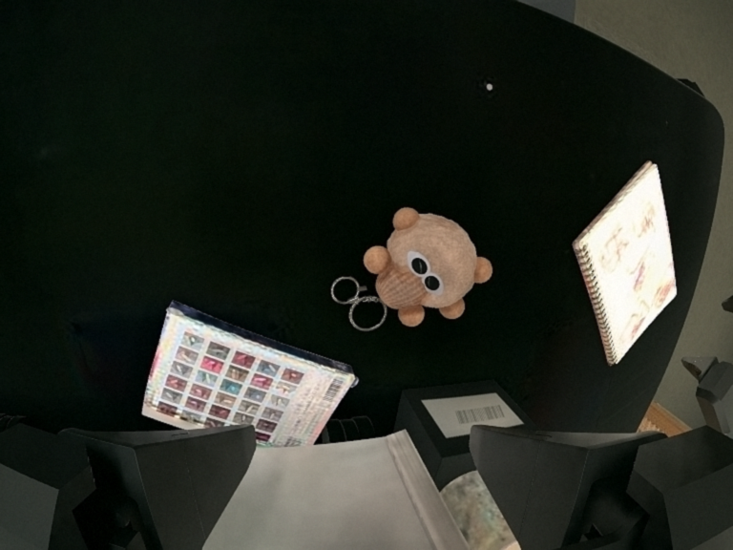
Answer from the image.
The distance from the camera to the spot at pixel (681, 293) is 42.7 centimetres.
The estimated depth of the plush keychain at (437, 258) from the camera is 23.2 centimetres.
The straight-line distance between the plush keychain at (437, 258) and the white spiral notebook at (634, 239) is 27.1 centimetres.
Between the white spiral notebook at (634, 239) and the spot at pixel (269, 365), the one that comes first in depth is the spot at pixel (269, 365).
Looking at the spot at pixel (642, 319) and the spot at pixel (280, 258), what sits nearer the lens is the spot at pixel (280, 258).
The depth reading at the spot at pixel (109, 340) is 23.9 centimetres.
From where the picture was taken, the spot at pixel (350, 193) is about 25.3 centimetres away.
